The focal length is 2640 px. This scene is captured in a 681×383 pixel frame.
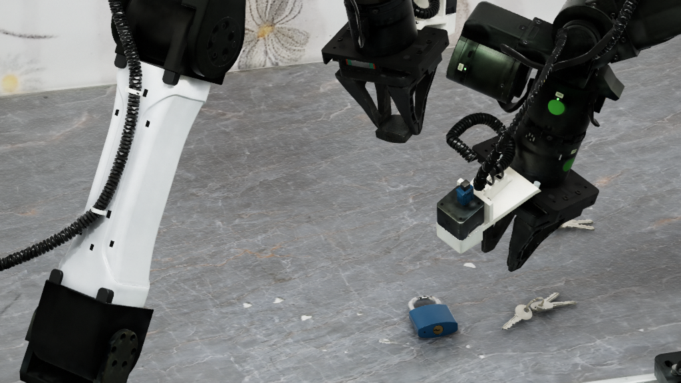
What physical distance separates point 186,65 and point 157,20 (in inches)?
1.77

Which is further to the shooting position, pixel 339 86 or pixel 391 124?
pixel 339 86

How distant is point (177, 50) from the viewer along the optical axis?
83.44 inches

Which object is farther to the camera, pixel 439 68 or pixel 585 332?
pixel 439 68

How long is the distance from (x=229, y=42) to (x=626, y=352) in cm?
49.7

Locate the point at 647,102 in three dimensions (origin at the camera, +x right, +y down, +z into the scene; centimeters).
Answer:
(32.8, -9.6, 282.3)

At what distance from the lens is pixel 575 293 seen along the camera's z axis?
247.5cm

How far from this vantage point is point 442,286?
8.176 ft

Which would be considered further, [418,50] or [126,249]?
[418,50]

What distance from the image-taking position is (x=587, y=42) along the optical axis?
7.112ft

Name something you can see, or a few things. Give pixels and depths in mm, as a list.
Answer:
- blue padlock (431,322): 2404 mm

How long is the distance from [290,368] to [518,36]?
1.238ft

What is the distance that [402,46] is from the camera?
7.826 feet

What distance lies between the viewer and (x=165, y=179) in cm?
216.2

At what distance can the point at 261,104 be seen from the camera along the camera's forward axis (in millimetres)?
2838

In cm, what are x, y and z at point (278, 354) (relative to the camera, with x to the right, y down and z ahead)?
(-5.6, 14.7, 239.3)

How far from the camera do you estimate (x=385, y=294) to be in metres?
2.480

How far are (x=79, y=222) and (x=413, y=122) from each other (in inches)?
16.35
